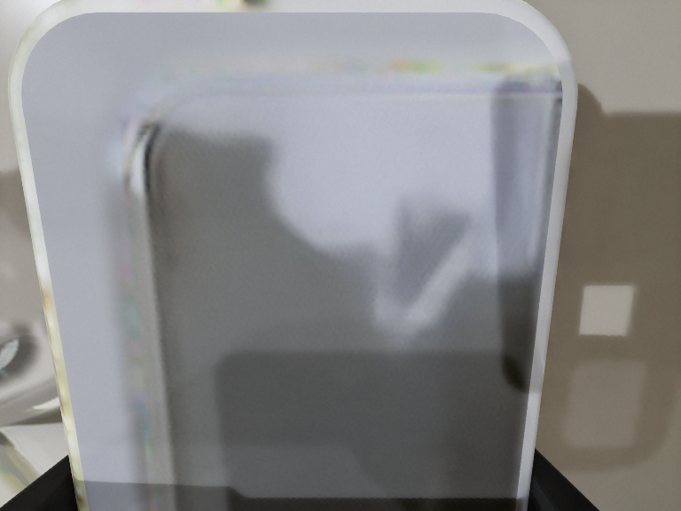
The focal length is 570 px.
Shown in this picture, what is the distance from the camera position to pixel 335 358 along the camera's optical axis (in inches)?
3.19

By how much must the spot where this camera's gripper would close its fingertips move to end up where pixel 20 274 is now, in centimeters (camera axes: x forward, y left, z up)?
(5.9, 8.5, 3.3)

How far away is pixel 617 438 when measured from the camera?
18.0 cm

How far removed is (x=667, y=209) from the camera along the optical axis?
157mm

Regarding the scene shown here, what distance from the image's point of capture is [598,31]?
0.143m

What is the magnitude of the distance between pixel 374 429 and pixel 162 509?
36 mm

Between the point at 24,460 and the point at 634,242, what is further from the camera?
the point at 24,460

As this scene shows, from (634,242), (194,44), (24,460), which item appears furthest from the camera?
(24,460)

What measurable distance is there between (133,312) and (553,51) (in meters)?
0.064

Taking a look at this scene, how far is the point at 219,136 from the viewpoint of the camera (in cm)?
7.1

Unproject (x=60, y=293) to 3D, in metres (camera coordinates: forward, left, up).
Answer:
(0.078, 0.038, -0.005)

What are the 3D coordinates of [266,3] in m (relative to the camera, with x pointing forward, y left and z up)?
(0.067, 0.009, 0.029)

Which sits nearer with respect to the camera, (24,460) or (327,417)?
(327,417)

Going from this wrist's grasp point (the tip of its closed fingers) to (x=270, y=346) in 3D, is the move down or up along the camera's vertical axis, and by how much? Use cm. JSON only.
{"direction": "up", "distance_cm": 2.5}

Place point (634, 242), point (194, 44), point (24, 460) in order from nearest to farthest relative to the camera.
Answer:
point (194, 44) → point (634, 242) → point (24, 460)

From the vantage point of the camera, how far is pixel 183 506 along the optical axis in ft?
0.292

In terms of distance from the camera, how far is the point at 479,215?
0.075 metres

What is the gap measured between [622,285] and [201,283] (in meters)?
0.132

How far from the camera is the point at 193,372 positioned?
8.2 centimetres

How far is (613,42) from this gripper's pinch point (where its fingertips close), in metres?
0.124

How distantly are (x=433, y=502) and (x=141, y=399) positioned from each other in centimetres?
4.7

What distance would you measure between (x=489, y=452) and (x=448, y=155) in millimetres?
45

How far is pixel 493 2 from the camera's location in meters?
0.067

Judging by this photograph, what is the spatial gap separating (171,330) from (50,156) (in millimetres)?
27

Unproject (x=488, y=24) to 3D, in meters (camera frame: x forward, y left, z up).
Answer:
(0.068, -0.017, 0.027)

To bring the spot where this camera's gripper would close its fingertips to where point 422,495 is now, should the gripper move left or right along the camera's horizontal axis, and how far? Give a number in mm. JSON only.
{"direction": "right", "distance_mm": 19}

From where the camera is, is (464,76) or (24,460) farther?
(24,460)
